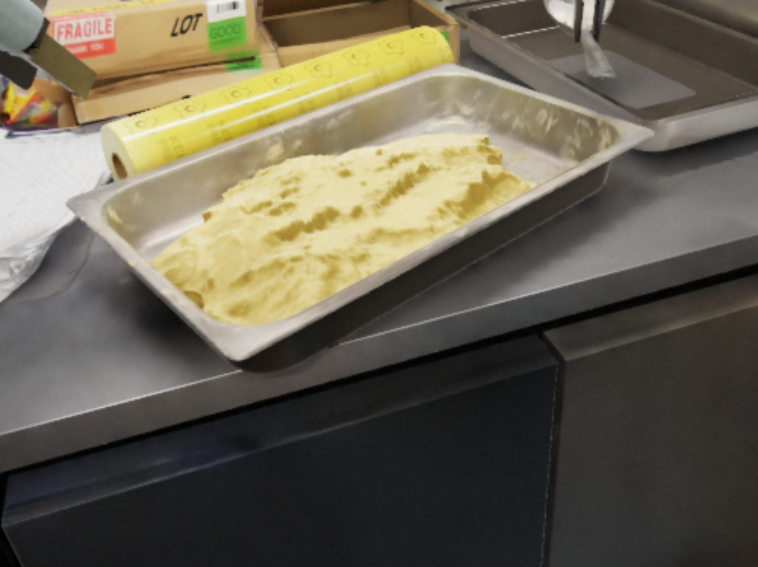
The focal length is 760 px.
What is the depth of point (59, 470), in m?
0.639
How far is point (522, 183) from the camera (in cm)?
82.3
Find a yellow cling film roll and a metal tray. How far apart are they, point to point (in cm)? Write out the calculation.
Yellow cling film roll: at (332, 85), depth ~ 94.6 cm
Metal tray: at (533, 121), depth ~ 94.3 cm
Difference across the image ~ 25.3 cm
Depth difference = 94.6 - 94.3 = 0.3 cm
Total distance = sqrt(difference across the image**2 + depth difference**2) = sqrt(25.3**2 + 0.3**2) = 25.3 cm
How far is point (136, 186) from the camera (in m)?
0.784
